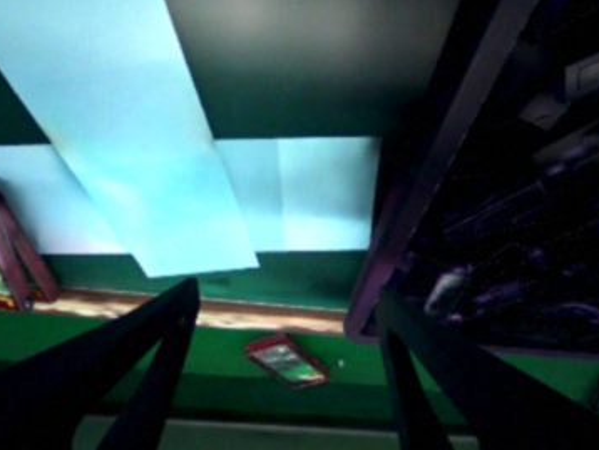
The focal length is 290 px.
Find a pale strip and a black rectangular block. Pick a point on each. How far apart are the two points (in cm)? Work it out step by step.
Pale strip: at (327, 174), depth ≈ 17.5 cm
Black rectangular block: at (449, 286), depth ≈ 17.3 cm
Difference in the image plane ≈ 9.8 cm
Depth difference = 17.5 - 17.3 = 0.2 cm
Straight-line distance = √(difference in the image plane² + depth difference²) = √(9.8² + 0.2²) = 9.8 cm
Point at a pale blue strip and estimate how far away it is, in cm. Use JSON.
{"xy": [54, 47], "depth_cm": 13.3}
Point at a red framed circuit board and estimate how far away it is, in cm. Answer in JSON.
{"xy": [302, 363], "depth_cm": 33.7}
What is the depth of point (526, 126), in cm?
12.0
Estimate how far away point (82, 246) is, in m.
0.22
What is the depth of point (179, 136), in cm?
15.8
